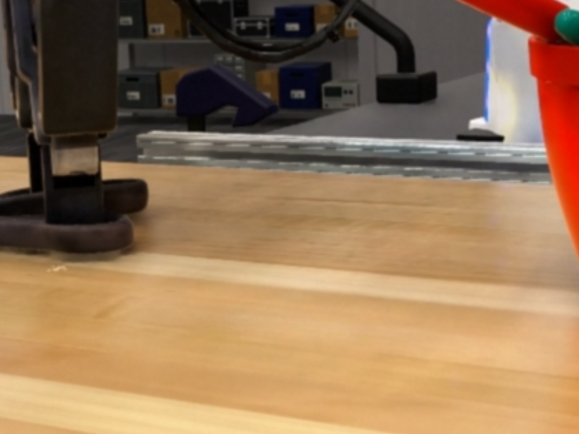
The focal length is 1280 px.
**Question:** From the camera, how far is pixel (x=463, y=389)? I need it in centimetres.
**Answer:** 32.4 centimetres

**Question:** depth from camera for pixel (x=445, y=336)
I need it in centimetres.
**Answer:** 36.8 centimetres

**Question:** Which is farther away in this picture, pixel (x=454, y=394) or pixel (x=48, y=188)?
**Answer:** pixel (x=48, y=188)

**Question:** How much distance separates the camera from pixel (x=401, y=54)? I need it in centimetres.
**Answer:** 129.4 centimetres

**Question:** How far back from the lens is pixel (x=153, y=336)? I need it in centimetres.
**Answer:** 38.4 centimetres

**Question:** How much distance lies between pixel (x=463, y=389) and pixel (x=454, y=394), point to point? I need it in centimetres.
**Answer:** 0.5 centimetres

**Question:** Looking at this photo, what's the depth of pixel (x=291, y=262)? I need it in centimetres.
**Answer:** 46.5 centimetres

